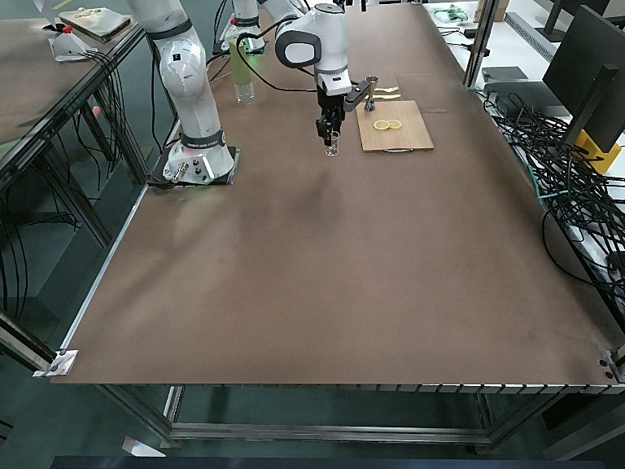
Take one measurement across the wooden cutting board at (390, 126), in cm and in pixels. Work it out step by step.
Real size: about 23.7 cm
Edges: (359, 128), (424, 125)
Size in pixels = sqrt((424 - 359)^2 + (128 - 125)^2) = 65 px
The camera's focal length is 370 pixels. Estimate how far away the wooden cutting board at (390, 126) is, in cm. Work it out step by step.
Depth = focal length * real size / size in pixels = 370 * 23.7 / 65 = 134.9 cm
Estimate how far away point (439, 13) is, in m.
2.157
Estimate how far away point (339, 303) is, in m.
0.842
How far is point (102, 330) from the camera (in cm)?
81.8
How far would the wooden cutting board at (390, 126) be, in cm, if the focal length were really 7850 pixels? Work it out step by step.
Depth = focal length * real size / size in pixels = 7850 * 23.7 / 65 = 2862.2 cm
